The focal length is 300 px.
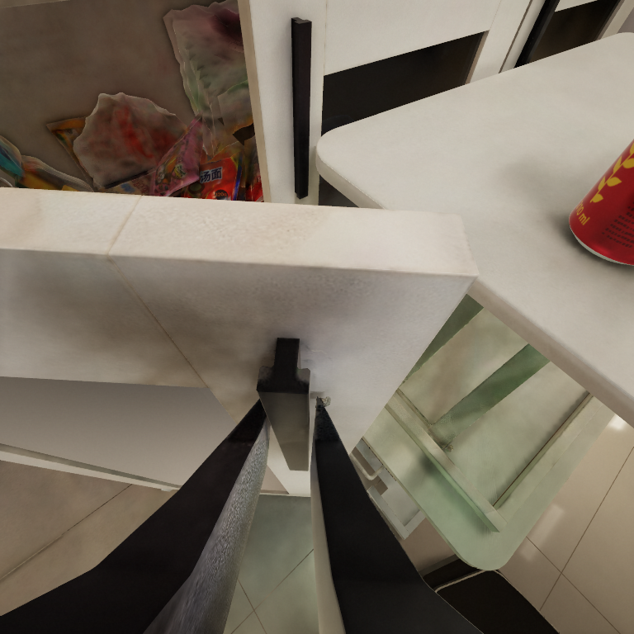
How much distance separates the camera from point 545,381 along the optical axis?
58.6 cm

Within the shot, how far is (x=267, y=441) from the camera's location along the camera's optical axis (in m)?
0.096

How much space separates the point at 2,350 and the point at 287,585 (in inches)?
34.29

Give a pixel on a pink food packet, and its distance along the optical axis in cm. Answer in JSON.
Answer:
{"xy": [189, 144], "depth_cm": 56.8}

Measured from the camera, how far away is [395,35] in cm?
29.5

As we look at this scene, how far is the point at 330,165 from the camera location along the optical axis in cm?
27.5

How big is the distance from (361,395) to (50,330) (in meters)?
0.096

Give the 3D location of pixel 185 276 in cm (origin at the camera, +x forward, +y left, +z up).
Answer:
(5.9, 2.6, 0.8)

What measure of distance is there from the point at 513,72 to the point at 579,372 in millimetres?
453

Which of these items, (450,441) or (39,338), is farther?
(450,441)

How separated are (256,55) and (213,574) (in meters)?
0.307

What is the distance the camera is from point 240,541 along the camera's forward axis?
7.9cm

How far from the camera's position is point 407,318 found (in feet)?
0.223

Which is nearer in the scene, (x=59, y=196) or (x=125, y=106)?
(x=59, y=196)

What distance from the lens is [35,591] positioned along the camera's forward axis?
2.267ft

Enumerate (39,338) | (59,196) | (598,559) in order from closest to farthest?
1. (59,196)
2. (39,338)
3. (598,559)

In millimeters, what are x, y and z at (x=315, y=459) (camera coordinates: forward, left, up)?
(79, 0, -37)

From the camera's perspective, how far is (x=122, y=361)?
9.7cm
